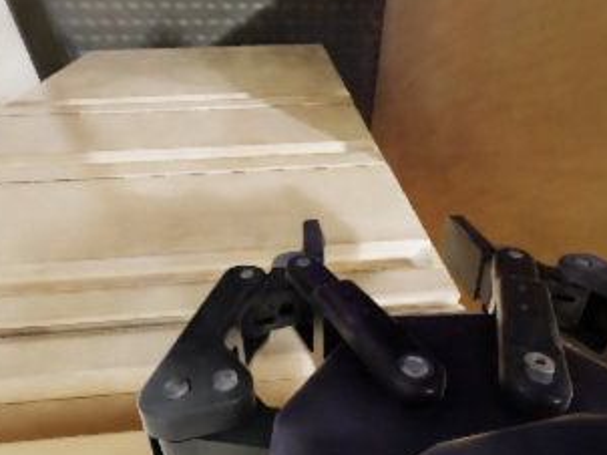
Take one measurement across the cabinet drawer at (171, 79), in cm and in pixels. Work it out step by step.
Actual size ≈ 38.2 cm
Opposite edges: (38, 84), (337, 73)
Apparent size = √((337 − 38)² + (84 − 73)²) = 299 px
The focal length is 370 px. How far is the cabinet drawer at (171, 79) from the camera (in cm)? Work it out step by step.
Distance from the camera = focal length × actual size ÷ apparent size = 370 × 38.2 ÷ 299 = 47.3 cm
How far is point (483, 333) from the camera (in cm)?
9.3
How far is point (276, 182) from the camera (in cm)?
26.9
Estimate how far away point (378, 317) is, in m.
0.089
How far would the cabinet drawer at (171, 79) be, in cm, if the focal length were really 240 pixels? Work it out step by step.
Distance from the camera = focal length × actual size ÷ apparent size = 240 × 38.2 ÷ 299 = 30.7 cm
